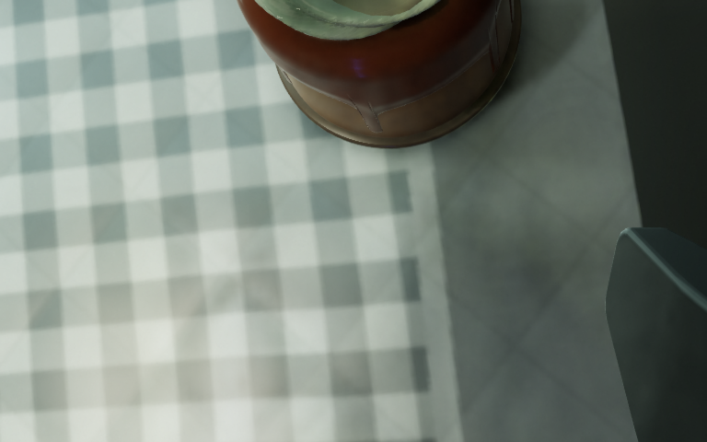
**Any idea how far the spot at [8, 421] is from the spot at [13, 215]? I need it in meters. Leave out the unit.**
0.053

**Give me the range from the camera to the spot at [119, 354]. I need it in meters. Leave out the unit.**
0.190

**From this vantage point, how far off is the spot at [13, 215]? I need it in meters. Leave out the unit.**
0.200

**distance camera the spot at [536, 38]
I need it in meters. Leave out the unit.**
0.183

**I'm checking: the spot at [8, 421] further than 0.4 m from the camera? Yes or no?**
No

